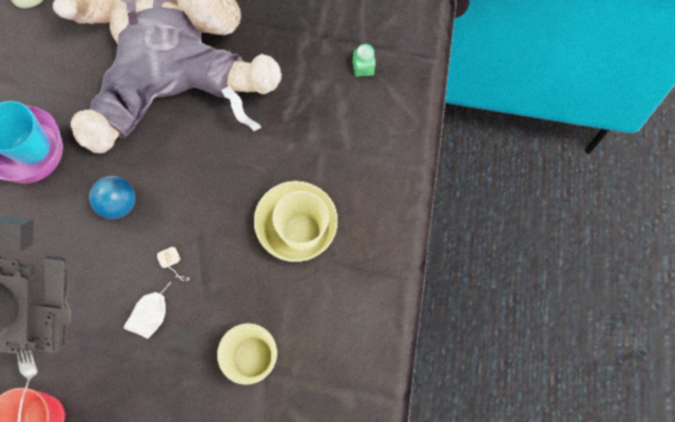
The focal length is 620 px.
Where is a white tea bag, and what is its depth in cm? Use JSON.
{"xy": [152, 308], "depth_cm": 88.6}
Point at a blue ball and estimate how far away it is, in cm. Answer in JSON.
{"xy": [110, 195], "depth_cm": 87.5}
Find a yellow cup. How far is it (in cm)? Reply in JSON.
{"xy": [237, 352], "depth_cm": 87.5}
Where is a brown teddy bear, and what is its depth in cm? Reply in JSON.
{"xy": [156, 36], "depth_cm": 91.8}
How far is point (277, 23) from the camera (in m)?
1.033
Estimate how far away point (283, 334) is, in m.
0.889
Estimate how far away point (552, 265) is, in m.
1.513
